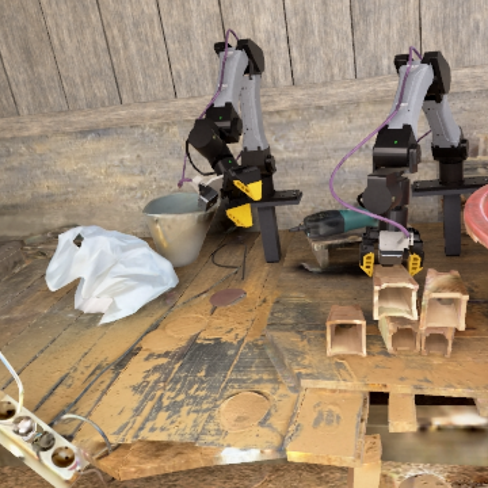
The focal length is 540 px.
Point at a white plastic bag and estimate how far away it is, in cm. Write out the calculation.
Location: (106, 273)
Edges: (58, 235), (147, 303)
Span in the image = √((147 − 58)² + (303 − 235)²) = 112 px
Actual span ≈ 28.6 cm
Distance from the camera = focal length × actual span ÷ span in the image = 540 × 28.6 ÷ 112 = 137.9 cm
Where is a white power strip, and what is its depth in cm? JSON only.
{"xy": [37, 435], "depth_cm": 96.1}
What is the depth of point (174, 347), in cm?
124.1
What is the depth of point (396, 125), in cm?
103.3
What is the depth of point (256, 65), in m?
1.39
